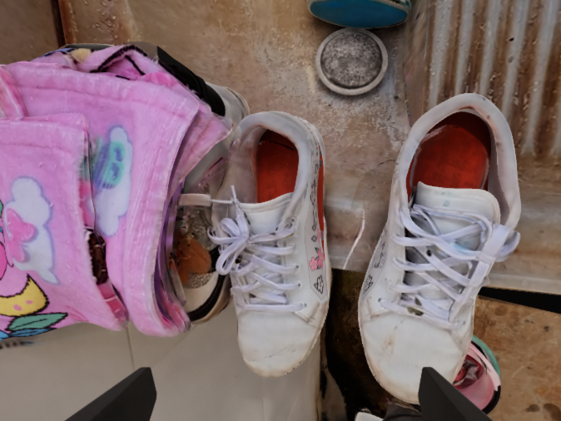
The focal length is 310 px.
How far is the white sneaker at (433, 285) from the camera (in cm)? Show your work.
Physical size ≈ 20.4 cm
Endpoints: (402, 400), (486, 98)
Size in the image = √((486 − 402)² + (400 − 98)²) = 313 px
Depth = focal length × physical size ÷ size in the image = 310 × 20.4 ÷ 313 = 20.2 cm
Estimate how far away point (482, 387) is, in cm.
101.5
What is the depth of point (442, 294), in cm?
20.1
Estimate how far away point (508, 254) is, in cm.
17.1
